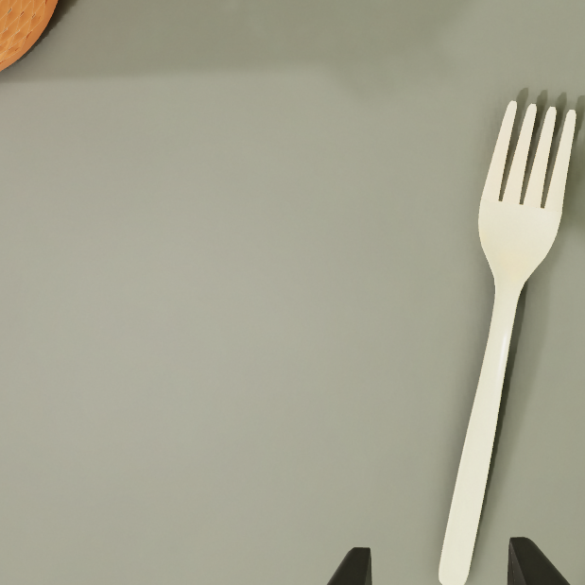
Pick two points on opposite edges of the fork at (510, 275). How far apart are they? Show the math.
Real span ≈ 15.6 cm
Opposite edges: (464, 584), (536, 107)
Span in pixels = √((536 − 464)² + (584 − 107)²) = 482 px
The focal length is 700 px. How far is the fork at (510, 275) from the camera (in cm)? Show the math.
Depth = focal length × real span / span in pixels = 700 × 15.6 / 482 = 22.7 cm
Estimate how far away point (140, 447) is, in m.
0.233
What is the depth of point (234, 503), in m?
0.235
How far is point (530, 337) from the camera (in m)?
0.219
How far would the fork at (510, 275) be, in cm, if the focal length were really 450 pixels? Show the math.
Depth = focal length × real span / span in pixels = 450 × 15.6 / 482 = 14.6 cm
